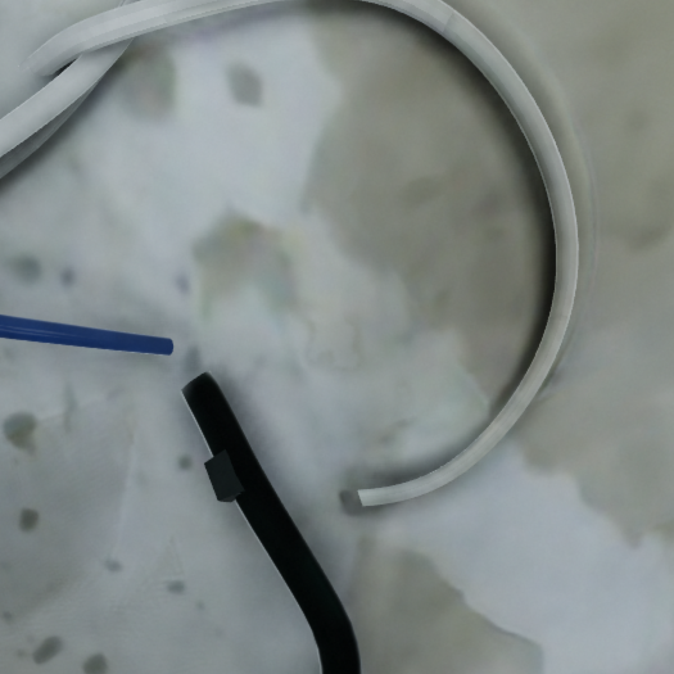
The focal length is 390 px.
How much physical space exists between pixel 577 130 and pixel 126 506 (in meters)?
0.171

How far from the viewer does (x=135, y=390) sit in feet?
0.371

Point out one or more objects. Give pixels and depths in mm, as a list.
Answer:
- black tie [234, 464]: 92 mm

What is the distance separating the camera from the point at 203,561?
107 mm

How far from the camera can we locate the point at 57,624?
0.102 metres

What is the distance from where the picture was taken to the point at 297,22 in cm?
12.8

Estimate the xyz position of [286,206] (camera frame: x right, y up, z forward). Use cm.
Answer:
(-1.5, 3.3, 12.2)

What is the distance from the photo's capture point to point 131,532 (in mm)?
107

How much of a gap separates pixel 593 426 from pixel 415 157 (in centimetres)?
9.5

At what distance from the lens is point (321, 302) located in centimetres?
11.9

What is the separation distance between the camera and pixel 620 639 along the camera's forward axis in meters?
0.109

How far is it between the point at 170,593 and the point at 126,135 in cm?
13.7

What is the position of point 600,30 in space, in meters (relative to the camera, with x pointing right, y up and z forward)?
(0.070, 0.077, 0.132)

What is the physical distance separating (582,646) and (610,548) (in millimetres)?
34

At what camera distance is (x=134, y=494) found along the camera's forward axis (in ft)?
0.356

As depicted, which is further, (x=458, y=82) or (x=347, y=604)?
(x=458, y=82)
